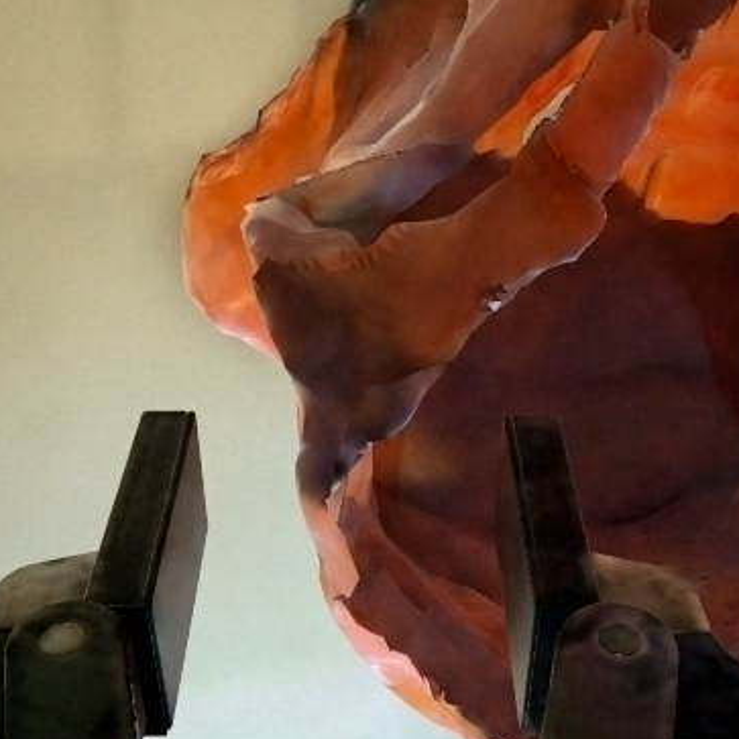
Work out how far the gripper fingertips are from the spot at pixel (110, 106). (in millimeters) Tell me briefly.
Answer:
165 millimeters in a straight line.
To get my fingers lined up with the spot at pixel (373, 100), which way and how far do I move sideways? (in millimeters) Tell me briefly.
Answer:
For the spot at pixel (373, 100): 4 millimeters right.
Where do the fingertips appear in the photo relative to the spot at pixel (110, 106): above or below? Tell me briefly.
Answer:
The fingertips appear below the spot at pixel (110, 106) in the photo.
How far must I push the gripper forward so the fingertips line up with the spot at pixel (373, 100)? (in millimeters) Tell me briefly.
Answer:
About 133 millimeters, forward only.
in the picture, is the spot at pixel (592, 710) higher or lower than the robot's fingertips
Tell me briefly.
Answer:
In the picture, the spot at pixel (592, 710) appears lower than the robot's fingertips.
